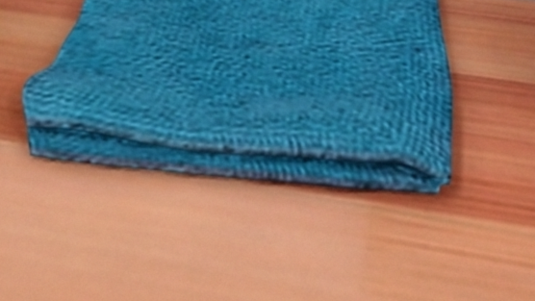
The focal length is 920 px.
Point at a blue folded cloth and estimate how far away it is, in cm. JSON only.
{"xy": [210, 35], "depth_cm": 25.7}
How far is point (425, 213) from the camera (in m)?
0.21
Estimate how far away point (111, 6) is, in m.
0.27
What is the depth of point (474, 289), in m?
0.19
